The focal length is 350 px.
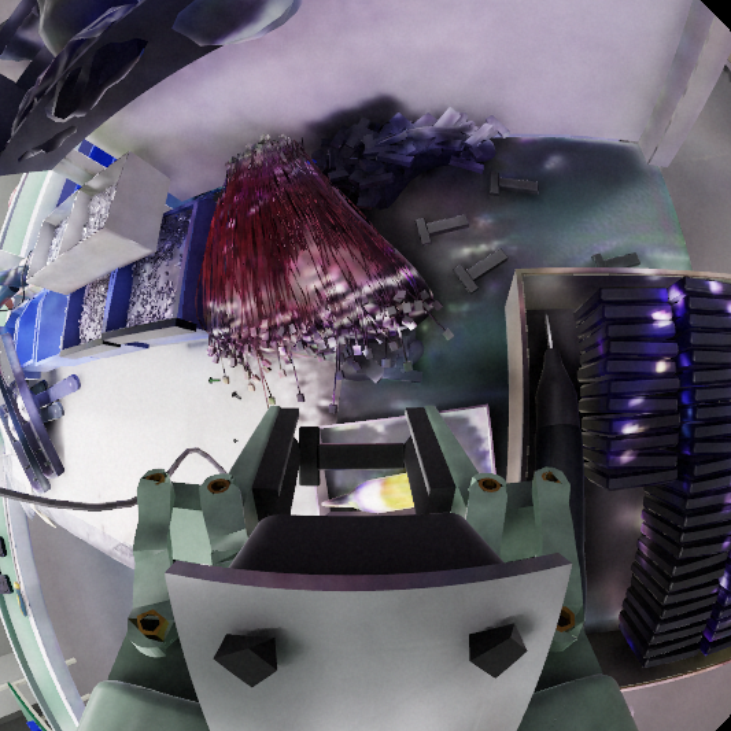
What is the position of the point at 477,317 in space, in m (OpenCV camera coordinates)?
(0.088, -0.037, 0.265)

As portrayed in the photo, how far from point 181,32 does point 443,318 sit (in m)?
0.26

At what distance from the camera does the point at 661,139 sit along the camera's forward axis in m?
0.19

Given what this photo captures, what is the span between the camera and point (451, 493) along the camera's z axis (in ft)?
0.31

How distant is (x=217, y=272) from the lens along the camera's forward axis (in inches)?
10.58

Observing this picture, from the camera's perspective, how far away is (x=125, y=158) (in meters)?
0.24

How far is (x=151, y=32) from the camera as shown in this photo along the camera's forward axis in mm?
89

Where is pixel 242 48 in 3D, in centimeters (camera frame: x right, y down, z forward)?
(-8.7, -23.7, 17.7)

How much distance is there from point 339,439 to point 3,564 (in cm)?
122.4

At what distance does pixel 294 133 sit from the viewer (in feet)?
0.94

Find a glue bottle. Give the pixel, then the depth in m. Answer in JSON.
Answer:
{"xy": [386, 497], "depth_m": 0.236}

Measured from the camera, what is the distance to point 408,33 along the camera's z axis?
0.566ft

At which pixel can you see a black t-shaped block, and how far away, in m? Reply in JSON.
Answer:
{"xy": [372, 453], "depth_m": 0.139}

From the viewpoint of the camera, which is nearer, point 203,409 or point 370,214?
point 370,214

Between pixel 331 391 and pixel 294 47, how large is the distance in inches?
11.00

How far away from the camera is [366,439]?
27.2 cm

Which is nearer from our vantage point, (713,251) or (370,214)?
(370,214)

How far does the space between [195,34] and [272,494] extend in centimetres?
20.5

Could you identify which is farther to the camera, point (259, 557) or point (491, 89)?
point (491, 89)
